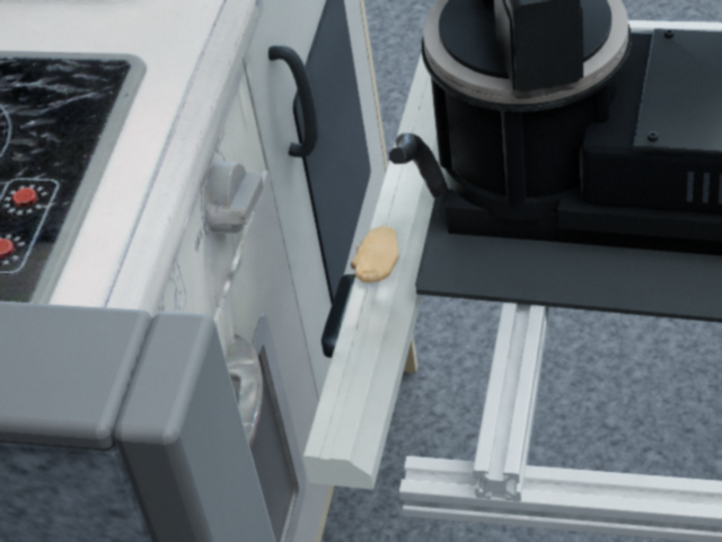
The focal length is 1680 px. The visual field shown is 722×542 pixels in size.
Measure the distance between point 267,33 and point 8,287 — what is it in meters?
0.29

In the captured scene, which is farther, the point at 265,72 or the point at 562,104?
the point at 265,72

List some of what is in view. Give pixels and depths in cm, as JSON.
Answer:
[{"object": "oven knob", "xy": [229, 177], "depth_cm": 93.3}]

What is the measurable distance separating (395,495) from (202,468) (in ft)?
3.51

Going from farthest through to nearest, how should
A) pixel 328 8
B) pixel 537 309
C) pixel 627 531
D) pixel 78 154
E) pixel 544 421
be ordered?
pixel 544 421 → pixel 328 8 → pixel 78 154 → pixel 537 309 → pixel 627 531

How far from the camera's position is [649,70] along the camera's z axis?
779 mm

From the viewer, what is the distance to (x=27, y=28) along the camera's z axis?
3.212 ft

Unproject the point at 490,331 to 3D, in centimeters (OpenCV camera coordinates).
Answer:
(12.5, 5.9, 162.7)

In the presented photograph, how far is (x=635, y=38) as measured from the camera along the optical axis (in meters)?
0.80

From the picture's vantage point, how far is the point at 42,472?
1.478 ft

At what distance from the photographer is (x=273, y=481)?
110.7 centimetres

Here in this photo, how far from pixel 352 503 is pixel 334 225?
14.43 inches

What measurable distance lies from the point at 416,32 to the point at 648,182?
123.3cm

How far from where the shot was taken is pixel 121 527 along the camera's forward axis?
1.521ft

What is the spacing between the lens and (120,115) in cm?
90.7

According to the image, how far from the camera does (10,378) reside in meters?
0.45

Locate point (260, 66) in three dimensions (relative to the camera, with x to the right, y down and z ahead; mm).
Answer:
(-62, -125, 1028)

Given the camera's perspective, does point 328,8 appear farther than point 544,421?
No
